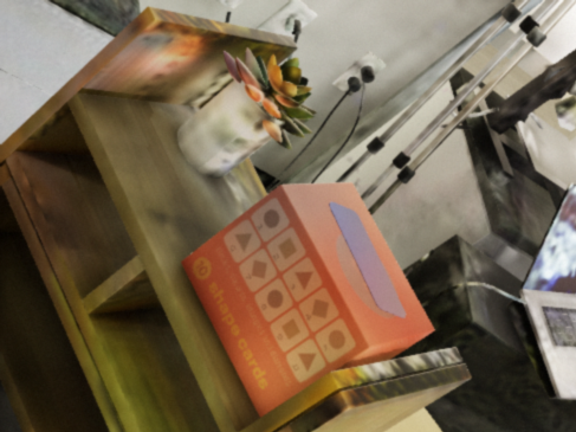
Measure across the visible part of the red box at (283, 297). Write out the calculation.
Physical size ≈ 13.7 cm
Edge pixels: (217, 332), (387, 245)
Apparent size = √((387 − 217)² + (332 − 245)²) = 191 px
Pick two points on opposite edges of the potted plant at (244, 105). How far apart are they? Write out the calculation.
Physical size ≈ 11.1 cm
Edge pixels: (177, 132), (308, 80)
Apparent size = √((308 − 177)² + (132 − 80)²) = 141 px
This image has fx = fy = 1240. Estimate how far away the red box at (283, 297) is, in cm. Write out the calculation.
Distance = focal length × physical size ÷ apparent size = 1240 × 13.7 ÷ 191 = 88.9 cm
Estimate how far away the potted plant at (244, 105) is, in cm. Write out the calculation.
Distance = focal length × physical size ÷ apparent size = 1240 × 11.1 ÷ 141 = 97.6 cm
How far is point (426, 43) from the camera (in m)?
2.638
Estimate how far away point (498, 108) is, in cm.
260.2
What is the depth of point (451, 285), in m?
2.410
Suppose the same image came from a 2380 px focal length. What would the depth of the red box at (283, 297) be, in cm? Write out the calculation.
Distance = focal length × physical size ÷ apparent size = 2380 × 13.7 ÷ 191 = 170.7 cm
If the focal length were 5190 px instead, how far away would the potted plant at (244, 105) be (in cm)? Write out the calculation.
Distance = focal length × physical size ÷ apparent size = 5190 × 11.1 ÷ 141 = 408.6 cm
